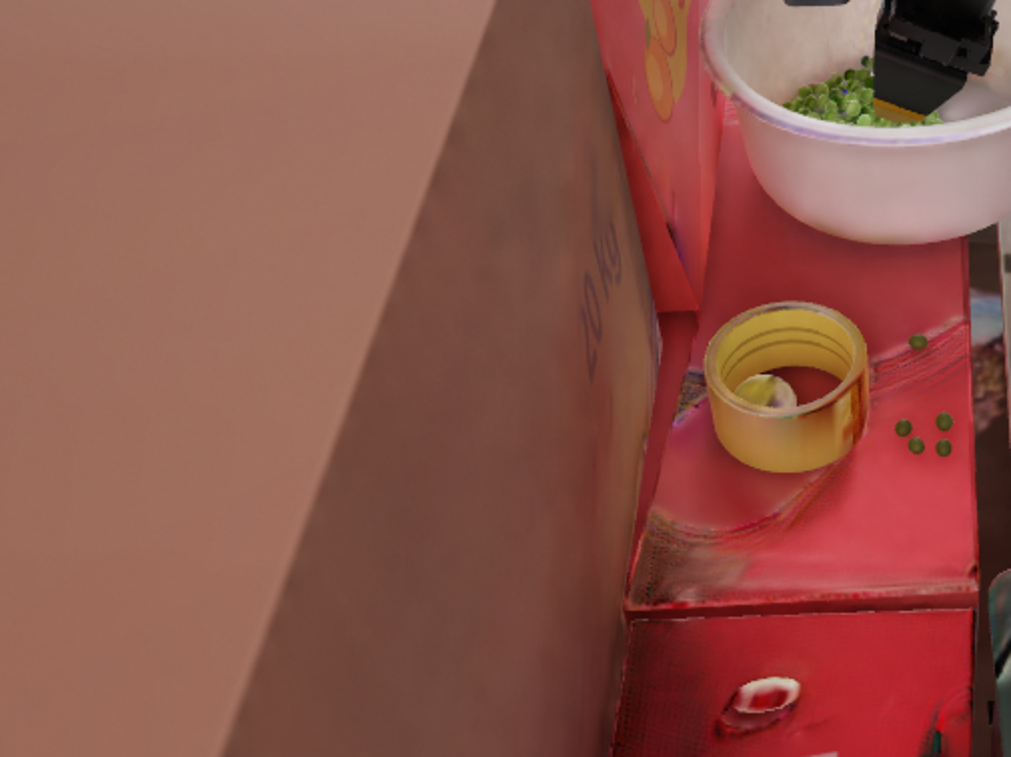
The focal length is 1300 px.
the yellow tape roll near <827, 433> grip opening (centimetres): 8.8
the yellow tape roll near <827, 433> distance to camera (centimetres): 70.8
